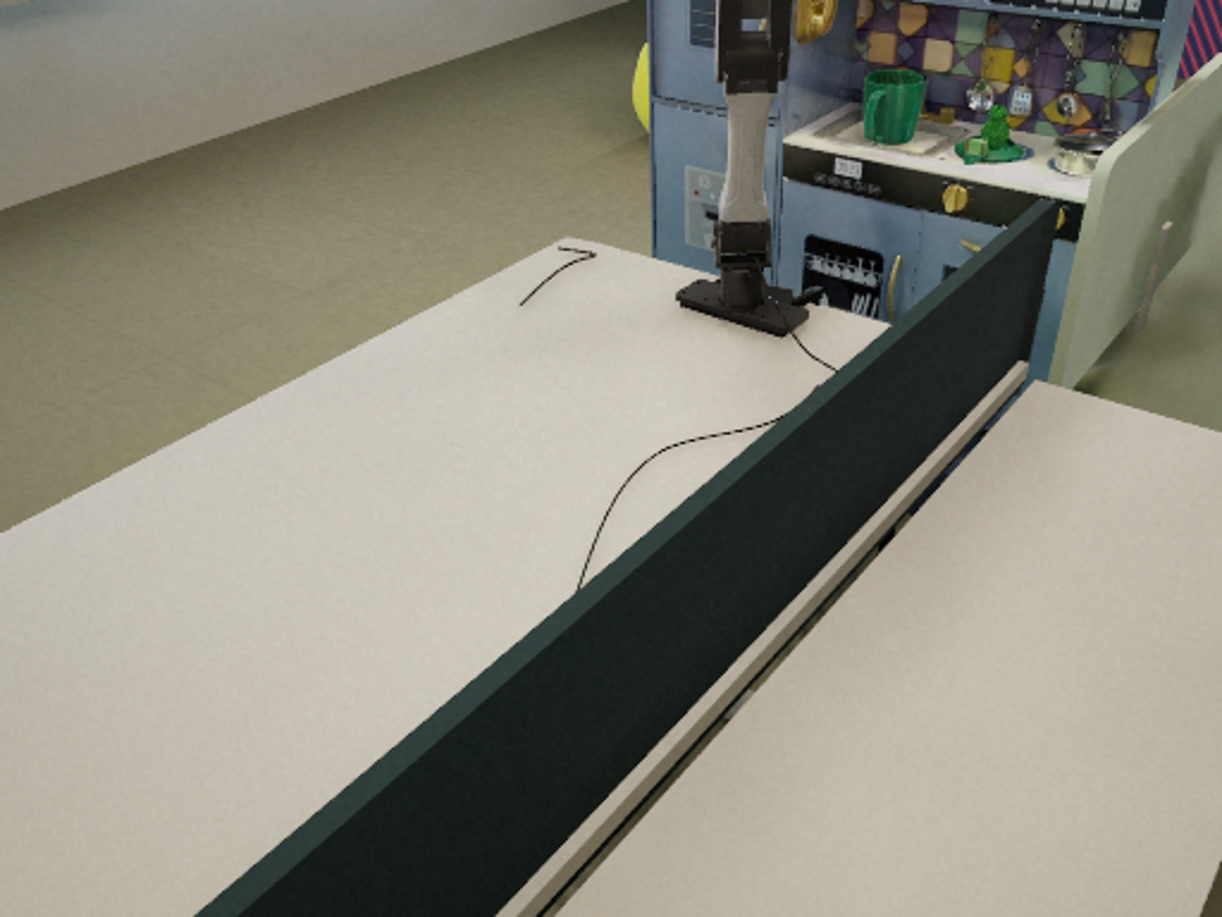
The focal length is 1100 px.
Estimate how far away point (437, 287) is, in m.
3.493
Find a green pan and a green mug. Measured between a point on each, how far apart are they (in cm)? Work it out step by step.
Green pan: at (963, 149), depth ≈ 171.4 cm
Green mug: at (893, 87), depth ≈ 172.3 cm
Offset across the image ≈ 14.6 cm
Depth offset = 172.3 − 171.4 = 0.9 cm
Straight-line distance = √(offset across the image² + depth offset²) = √(14.6² + 0.9²) = 14.6 cm
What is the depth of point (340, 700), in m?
1.035
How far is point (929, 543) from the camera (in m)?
1.190
